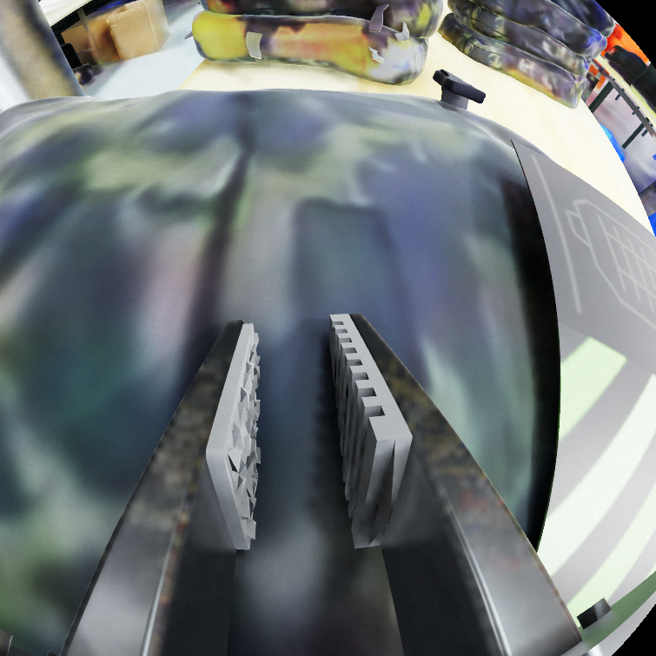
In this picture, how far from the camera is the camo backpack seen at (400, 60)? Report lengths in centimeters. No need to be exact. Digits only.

42

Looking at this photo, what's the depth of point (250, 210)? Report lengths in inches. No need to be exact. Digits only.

4

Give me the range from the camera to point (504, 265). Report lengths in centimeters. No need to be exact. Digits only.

10

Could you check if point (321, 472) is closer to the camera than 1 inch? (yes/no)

No.

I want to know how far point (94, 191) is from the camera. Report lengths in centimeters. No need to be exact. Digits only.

9

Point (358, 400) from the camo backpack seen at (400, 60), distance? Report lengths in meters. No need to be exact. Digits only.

0.64

